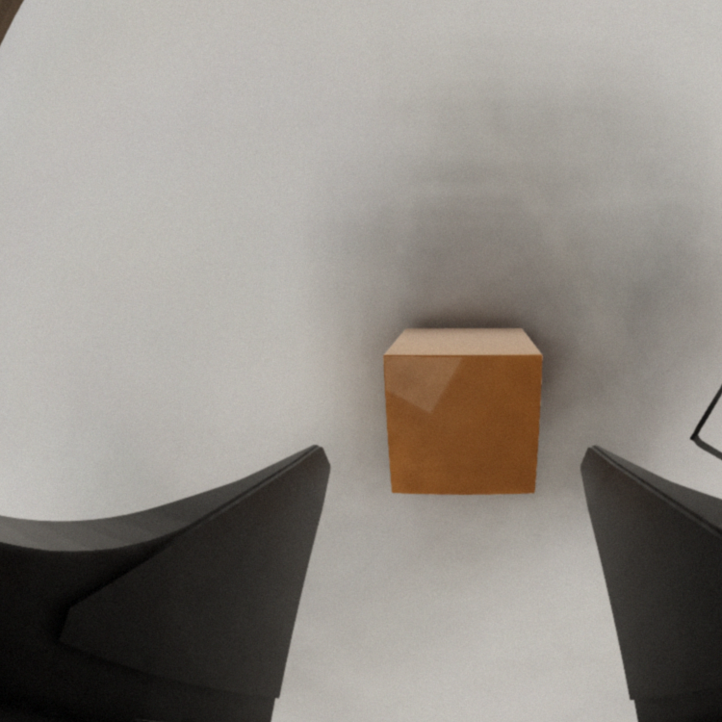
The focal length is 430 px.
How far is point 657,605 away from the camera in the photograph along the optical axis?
0.190ft

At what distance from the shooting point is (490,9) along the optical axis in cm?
10.9

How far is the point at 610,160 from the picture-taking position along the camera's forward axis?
11.3 centimetres

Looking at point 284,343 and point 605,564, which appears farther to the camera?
point 284,343

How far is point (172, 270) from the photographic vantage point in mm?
162

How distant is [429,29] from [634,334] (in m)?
0.133

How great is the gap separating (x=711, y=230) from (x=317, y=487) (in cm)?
15.7

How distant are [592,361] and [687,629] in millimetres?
101

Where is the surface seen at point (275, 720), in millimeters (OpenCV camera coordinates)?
(-82, 267, 240)

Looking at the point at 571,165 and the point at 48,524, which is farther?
the point at 571,165

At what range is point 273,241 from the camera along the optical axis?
14.9cm

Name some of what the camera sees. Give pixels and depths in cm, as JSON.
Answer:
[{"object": "orange block", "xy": [472, 391], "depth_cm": 10.3}]

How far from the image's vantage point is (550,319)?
0.132 metres

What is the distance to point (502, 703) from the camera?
0.612 feet

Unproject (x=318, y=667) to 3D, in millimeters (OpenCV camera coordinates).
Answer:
(-35, 177, 205)

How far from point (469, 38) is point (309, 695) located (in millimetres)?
350

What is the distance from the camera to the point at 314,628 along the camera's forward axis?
19.4 centimetres

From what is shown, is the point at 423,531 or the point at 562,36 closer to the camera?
the point at 562,36
